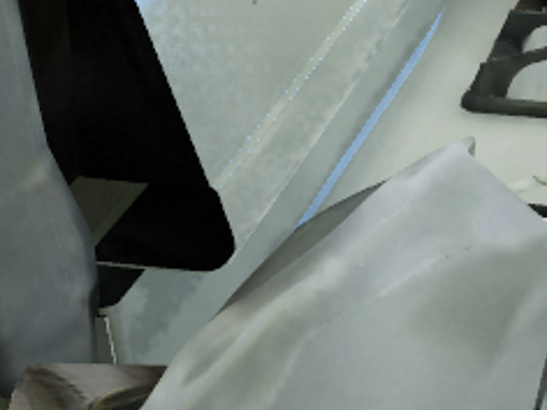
[INFO] distance camera to the spot at 156,378: 0.513 meters
[INFO] depth at the crumpled white sheet at 369,355: 0.447 meters
[INFO] estimated depth of the spot at 425,15: 1.180 meters
[INFO] the spot at 246,313 camera distance: 0.477 meters
[INFO] camera depth of the spot at 399,179: 0.463 meters
[INFO] depth at the spot at 202,218: 0.705 meters
[INFO] 3D dist the crumpled white sheet at 369,355 to the spot at 253,376: 0.033 meters
[INFO] depth of the spot at 253,376: 0.450 meters
